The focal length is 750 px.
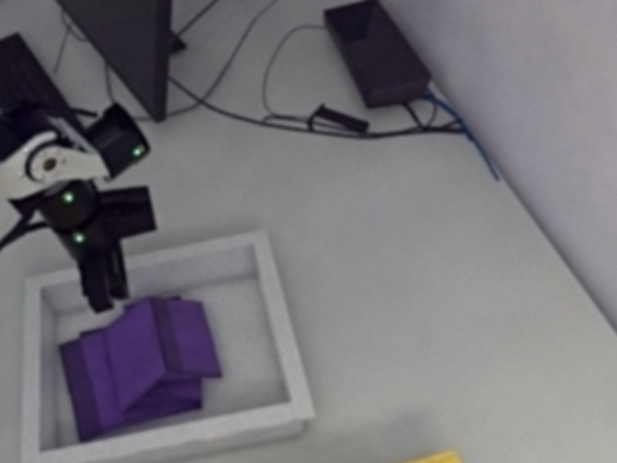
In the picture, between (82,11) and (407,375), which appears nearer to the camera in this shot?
(407,375)

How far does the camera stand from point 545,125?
105.6 cm

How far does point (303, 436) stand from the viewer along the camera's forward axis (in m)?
0.951

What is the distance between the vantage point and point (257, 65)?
4.620 ft

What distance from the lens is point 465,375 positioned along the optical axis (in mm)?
1000

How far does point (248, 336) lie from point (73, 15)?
801 millimetres

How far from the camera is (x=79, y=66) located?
1.432m

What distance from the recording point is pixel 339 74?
138.0 centimetres

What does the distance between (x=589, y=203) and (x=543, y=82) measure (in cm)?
16.7

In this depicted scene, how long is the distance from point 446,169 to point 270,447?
529mm

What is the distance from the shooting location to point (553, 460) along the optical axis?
932 mm

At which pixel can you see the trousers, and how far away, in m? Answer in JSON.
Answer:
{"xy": [120, 381], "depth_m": 0.971}

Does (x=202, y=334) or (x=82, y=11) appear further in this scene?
(x=82, y=11)

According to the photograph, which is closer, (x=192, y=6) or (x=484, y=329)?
(x=484, y=329)

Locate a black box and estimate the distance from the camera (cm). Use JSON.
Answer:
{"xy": [367, 32], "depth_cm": 137.3}

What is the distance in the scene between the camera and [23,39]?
1.474m

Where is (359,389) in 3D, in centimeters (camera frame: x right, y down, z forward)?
(6.1, 19.9, 98.9)

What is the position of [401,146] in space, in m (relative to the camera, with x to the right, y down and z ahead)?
(0.148, -0.141, 1.257)

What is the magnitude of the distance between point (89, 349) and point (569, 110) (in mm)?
702
